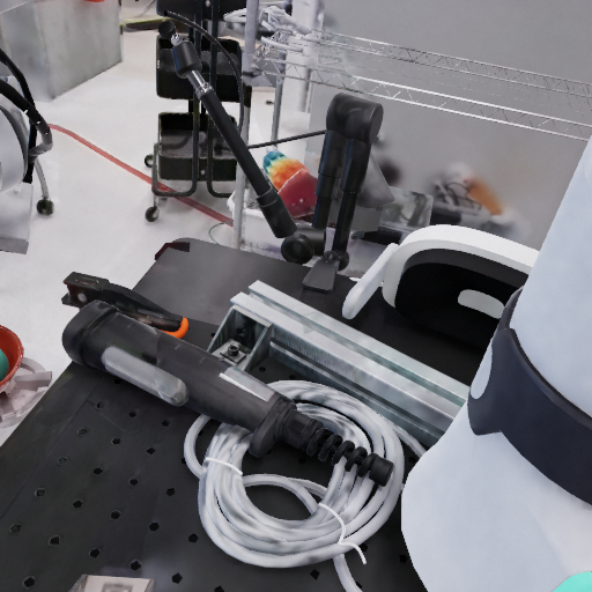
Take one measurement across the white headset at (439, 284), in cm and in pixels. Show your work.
Actual size ~ 9.7 cm
Edge pixels: (429, 328), (453, 225)
Size in pixels = sqrt((453 - 429)**2 + (328 - 225)**2) = 106 px
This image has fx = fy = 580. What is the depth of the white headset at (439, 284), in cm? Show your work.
Distance = focal length * actual size / size in pixels = 580 * 9.7 / 106 = 53.1 cm
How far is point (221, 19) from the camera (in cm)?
170.4
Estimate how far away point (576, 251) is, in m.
0.200
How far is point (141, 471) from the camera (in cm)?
38.4
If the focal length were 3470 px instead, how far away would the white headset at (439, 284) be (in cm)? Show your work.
Distance = focal length * actual size / size in pixels = 3470 * 9.7 / 106 = 317.5 cm
